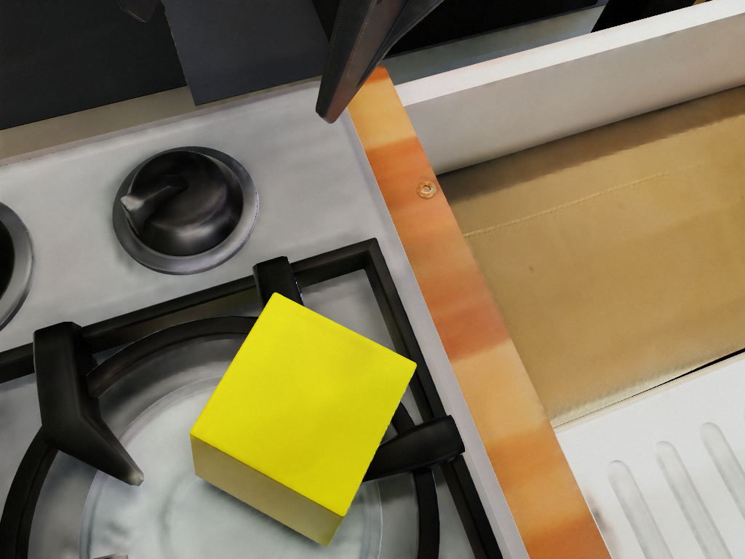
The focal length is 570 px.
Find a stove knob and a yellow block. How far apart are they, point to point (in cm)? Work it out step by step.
Stove knob: pixel (190, 220), depth ~ 18.1 cm
Yellow block: pixel (268, 442), depth ~ 13.0 cm
Difference across the image ~ 6.6 cm
Depth difference = 18.1 - 13.0 = 5.1 cm
Total distance = sqrt(difference across the image**2 + depth difference**2) = sqrt(6.6**2 + 5.1**2) = 8.3 cm
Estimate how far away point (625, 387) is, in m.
0.29
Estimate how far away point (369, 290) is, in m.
0.19
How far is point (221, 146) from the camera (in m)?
0.21
